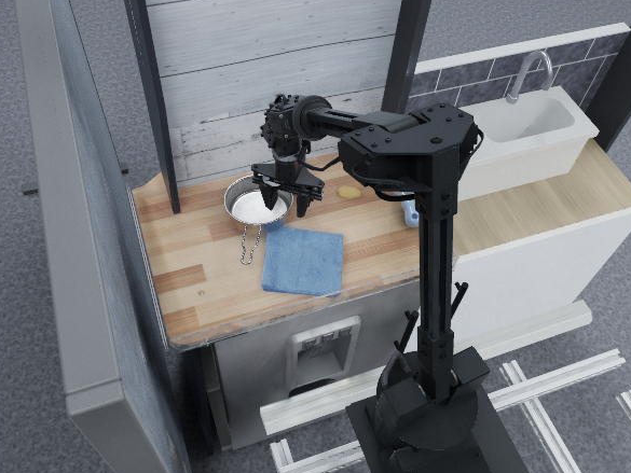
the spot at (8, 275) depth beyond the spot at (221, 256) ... 64.7cm
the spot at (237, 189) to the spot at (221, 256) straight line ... 11.2cm
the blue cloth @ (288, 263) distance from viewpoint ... 82.2cm
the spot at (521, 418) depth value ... 133.9cm
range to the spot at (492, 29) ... 218.0cm
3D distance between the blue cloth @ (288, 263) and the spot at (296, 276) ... 2.3cm
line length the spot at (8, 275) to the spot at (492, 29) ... 178.0cm
